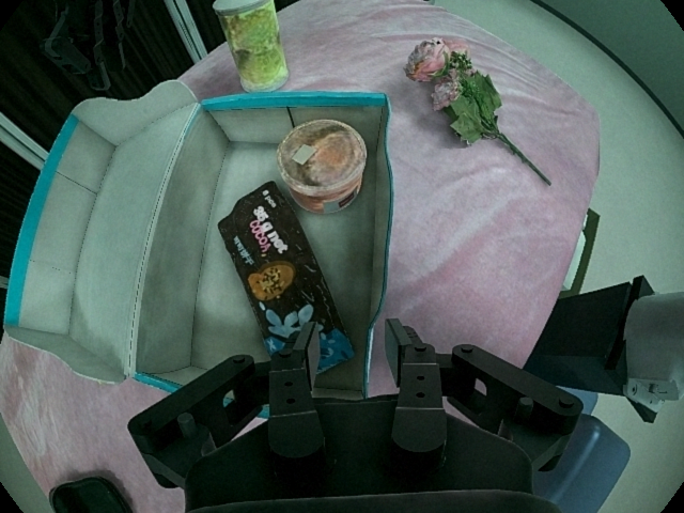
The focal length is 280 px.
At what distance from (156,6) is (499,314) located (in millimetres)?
947

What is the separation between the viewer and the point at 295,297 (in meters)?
0.261

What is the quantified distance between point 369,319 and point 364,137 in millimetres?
200

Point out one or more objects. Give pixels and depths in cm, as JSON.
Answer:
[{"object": "round jar", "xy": [329, 202], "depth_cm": 27.7}, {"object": "pink artificial flower bouquet", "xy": [426, 62], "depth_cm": 26.7}]

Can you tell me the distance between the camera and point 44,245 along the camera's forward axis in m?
0.210

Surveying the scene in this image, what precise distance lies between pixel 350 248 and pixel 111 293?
0.810ft

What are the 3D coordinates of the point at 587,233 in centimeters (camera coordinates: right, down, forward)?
(87.7, -8.2, 73.8)

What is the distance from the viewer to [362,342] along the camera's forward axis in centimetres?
27.0

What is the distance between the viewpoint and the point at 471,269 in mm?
292

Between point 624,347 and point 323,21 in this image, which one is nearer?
point 624,347

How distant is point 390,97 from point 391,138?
0.079 metres

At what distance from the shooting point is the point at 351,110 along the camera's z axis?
25.5cm

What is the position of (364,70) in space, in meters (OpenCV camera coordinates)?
(0.036, -0.294, 0.376)

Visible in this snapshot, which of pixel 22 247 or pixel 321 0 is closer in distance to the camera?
pixel 22 247

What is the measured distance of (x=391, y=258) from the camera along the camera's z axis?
29.7 centimetres

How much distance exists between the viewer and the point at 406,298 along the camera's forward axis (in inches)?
11.23

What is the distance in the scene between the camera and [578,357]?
31.7cm

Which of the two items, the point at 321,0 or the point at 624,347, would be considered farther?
the point at 321,0
